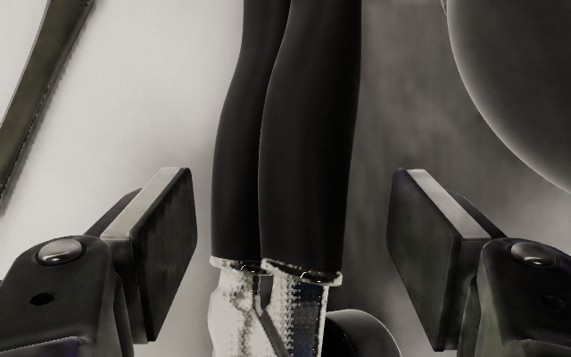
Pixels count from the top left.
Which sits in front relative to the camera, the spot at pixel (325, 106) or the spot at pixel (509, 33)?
spot at pixel (509, 33)

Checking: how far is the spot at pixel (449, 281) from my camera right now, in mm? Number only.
62

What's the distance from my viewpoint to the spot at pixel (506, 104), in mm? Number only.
72

